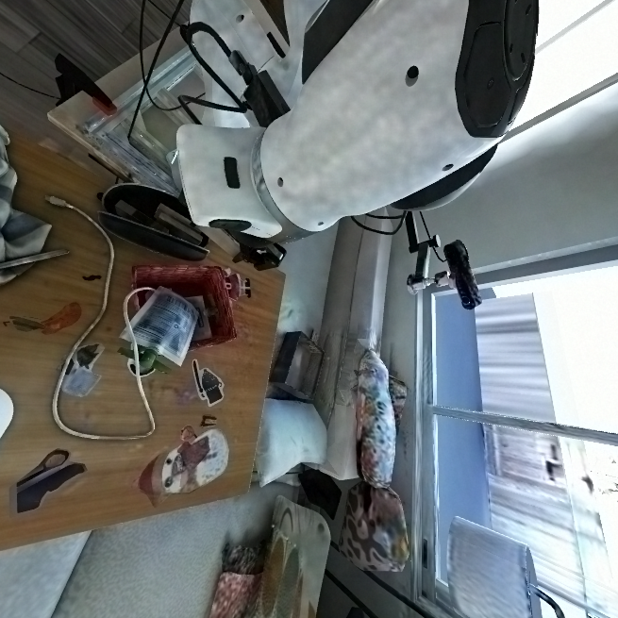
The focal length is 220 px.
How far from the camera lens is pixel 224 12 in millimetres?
347

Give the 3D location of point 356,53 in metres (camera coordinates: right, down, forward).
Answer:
(0.020, -0.110, 0.101)

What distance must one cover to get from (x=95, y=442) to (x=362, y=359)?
4.025ft

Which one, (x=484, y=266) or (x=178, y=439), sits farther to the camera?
(x=484, y=266)

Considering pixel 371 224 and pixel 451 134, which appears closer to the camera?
pixel 451 134

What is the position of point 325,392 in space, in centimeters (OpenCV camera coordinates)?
(9.5, 52.7, 136.7)

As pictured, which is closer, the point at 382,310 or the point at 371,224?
the point at 382,310

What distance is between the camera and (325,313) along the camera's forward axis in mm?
1631

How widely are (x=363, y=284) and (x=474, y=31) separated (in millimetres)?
1511

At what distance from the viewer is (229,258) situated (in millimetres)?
496

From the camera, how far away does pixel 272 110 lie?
0.721 ft

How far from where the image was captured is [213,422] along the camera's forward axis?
16.48 inches

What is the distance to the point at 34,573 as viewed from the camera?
53.7cm

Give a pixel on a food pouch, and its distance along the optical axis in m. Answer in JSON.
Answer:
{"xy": [152, 323], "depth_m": 0.299}

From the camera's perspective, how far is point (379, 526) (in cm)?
114.0

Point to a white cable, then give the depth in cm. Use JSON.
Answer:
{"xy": [63, 204], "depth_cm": 31.7}

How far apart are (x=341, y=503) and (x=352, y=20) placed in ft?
6.775

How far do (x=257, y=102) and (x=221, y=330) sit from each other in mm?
342

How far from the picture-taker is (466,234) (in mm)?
1642
